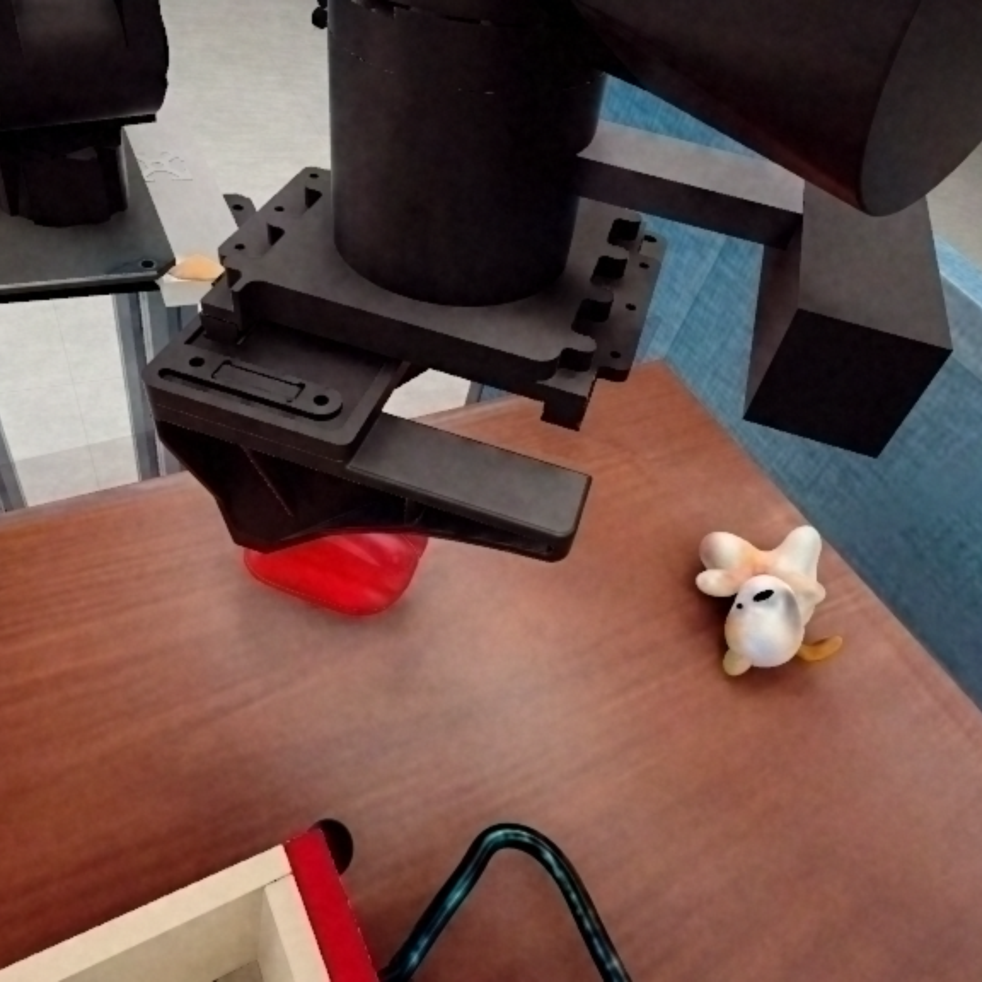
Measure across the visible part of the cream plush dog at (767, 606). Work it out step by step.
Actual span ≈ 5.1 cm
Edge pixels: (755, 549), (780, 664)
Span in the image = √((780 - 755)² + (664 - 549)²) = 118 px
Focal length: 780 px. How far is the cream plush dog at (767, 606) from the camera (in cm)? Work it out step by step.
Depth = focal length · actual span / span in the image = 780 · 5.1 / 118 = 33.7 cm
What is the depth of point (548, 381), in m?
0.166
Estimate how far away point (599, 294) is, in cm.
18.1
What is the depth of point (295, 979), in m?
0.148
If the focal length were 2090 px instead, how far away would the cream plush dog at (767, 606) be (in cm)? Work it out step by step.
Depth = focal length · actual span / span in the image = 2090 · 5.1 / 118 = 90.3 cm
